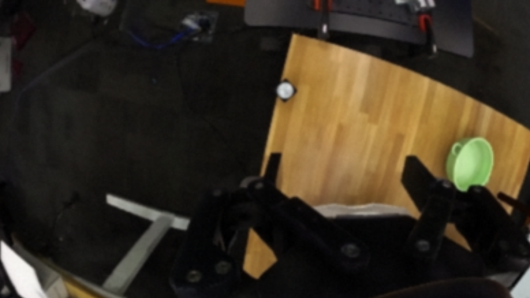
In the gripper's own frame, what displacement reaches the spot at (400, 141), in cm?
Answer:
21 centimetres to the right, 14 centimetres down, 37 centimetres forward
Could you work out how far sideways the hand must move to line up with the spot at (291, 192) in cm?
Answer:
5 centimetres to the left
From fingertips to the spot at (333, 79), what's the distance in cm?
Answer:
38 centimetres
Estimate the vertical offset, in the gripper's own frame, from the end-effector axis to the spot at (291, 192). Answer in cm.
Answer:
25 centimetres down
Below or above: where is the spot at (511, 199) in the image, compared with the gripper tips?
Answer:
below
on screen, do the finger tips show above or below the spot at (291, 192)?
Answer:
above
